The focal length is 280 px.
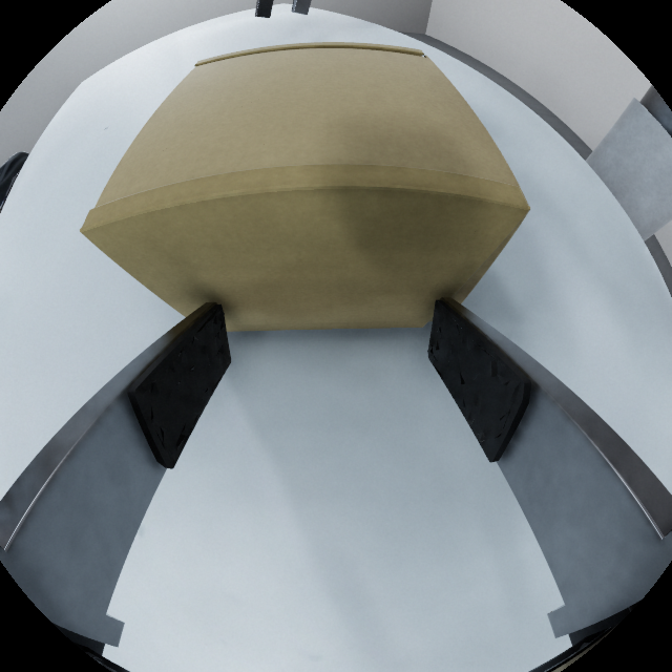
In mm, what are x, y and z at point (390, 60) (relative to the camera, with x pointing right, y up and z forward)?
(20, 103, 66)

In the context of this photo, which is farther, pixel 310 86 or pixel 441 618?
pixel 441 618

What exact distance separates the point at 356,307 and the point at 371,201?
52 mm

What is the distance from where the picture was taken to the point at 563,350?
121 millimetres

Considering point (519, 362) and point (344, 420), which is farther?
point (344, 420)

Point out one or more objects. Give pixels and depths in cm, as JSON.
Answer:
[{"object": "brown cardboard box", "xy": [229, 197], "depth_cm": 4.3}]

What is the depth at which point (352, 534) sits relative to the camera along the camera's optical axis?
9.8 cm

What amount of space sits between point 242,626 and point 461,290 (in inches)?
7.32

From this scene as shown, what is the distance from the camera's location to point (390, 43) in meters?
0.247

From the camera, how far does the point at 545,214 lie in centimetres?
14.8

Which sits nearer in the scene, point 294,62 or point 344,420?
point 294,62

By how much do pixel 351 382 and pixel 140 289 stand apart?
0.125 meters

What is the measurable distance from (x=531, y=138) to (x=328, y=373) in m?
0.301

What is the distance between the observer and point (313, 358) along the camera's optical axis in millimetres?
119

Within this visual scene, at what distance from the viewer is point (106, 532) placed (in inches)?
1.05

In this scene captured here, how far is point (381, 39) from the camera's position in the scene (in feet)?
0.833

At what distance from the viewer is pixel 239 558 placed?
3.65 inches

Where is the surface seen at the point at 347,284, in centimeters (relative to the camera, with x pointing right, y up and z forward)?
(0.3, 1.5, 7.9)
